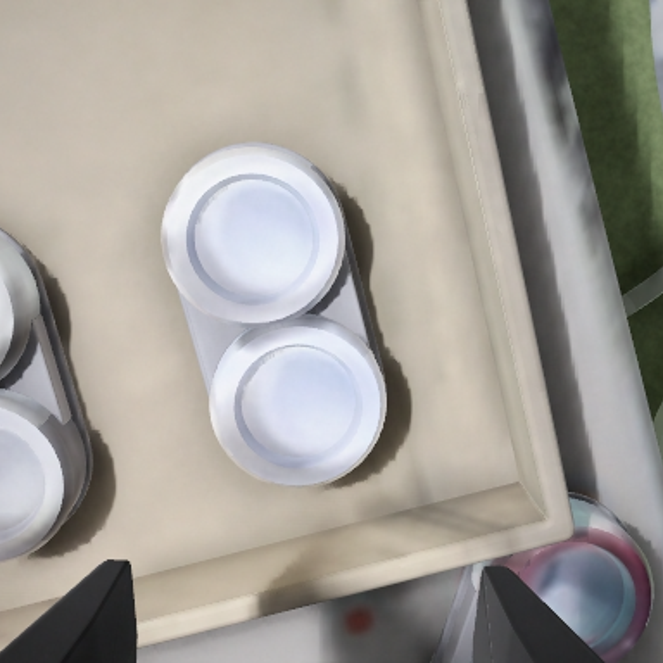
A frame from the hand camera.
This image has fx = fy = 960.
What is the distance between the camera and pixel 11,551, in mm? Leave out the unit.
153

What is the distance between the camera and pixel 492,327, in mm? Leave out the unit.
159

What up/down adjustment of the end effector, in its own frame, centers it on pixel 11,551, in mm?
20 down

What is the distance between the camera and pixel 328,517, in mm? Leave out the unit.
170

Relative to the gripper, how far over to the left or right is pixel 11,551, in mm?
48 left

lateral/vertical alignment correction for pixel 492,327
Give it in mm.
30 right / 9 up

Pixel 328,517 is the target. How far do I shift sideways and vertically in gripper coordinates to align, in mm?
2 right / 26 down

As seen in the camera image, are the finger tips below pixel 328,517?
yes

